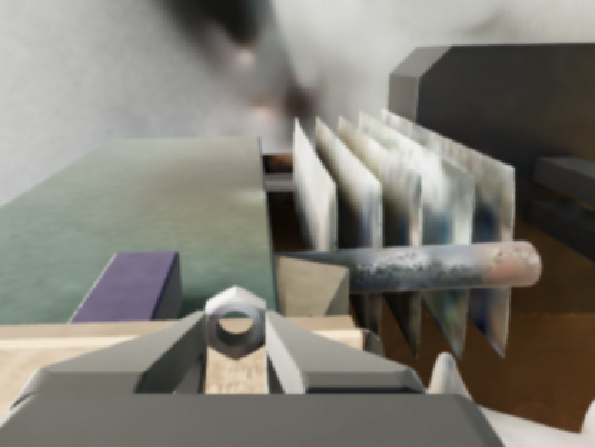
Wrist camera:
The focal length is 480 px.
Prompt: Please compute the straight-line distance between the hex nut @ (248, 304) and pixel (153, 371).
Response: About 0.065 m

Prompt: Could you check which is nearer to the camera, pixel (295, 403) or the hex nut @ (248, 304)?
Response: Pixel (295, 403)

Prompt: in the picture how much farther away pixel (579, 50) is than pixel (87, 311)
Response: About 0.724 m

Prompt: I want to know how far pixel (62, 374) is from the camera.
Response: About 0.073 m

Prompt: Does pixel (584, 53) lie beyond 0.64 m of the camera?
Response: Yes

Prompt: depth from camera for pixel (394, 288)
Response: About 0.550 m

